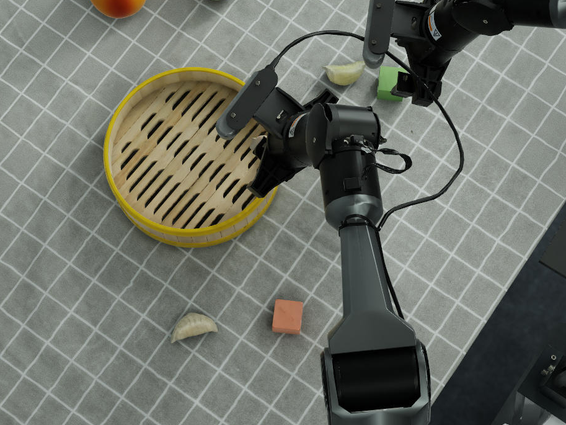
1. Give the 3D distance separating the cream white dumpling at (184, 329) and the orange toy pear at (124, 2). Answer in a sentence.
A straight line from the cream white dumpling at (184, 329) to the orange toy pear at (124, 2) would be 0.43 m long.
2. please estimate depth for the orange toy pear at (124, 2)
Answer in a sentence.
Along the camera's viewing axis, the orange toy pear at (124, 2) is 1.50 m out.
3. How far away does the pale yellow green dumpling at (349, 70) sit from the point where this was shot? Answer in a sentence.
From the look of it, the pale yellow green dumpling at (349, 70) is 1.50 m from the camera.
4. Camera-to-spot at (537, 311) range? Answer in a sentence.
The spot at (537, 311) sits 2.20 m from the camera.
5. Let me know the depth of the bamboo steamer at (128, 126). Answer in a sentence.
Looking through the camera, the bamboo steamer at (128, 126) is about 1.48 m away.
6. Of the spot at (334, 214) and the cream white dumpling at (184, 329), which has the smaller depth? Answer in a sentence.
In the comparison between the spot at (334, 214) and the cream white dumpling at (184, 329), the closer to the camera is the spot at (334, 214).
